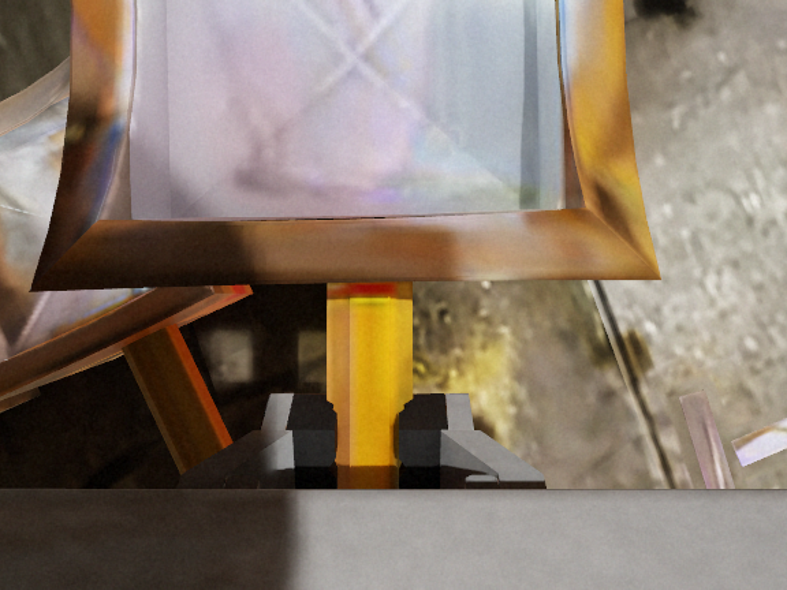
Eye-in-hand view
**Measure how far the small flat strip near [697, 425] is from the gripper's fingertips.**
24.9 cm

